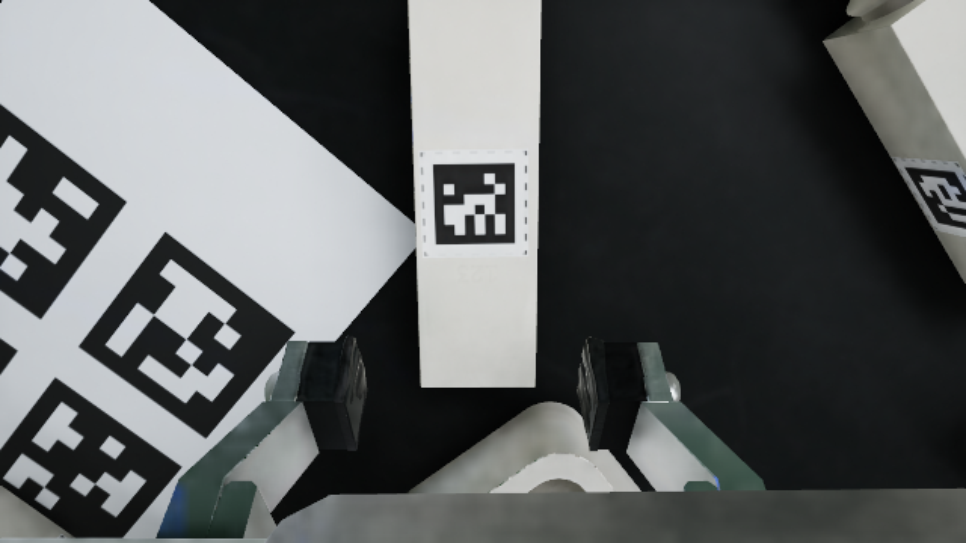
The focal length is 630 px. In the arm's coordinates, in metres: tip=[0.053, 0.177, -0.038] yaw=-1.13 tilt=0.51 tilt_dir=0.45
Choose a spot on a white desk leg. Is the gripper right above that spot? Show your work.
White desk leg: pixel (488, 121)
Spot straight below the gripper: (474, 324)
Gap right in the picture: about 0.004 m
Gap up in the picture: about 0.050 m
Picture right, in the arm's axes = (cos(yaw), sin(yaw)) = (cos(-1.13), sin(-1.13)) = (0.427, -0.904)
Picture up, in the arm's axes = (-sin(yaw), cos(yaw)) = (0.904, 0.427)
Move = gap right * picture right + gap up * picture up = 0.004 * (0.427, -0.904) + 0.050 * (0.904, 0.427) = (0.047, 0.018) m
Target = tip + move = (0.053, 0.177) + (0.047, 0.018) = (0.100, 0.195) m
Distance to move = sqrt(0.047^2 + 0.018^2) = 0.050 m
Lined up (within 0.02 m)? 0.050 >= 0.02, so no
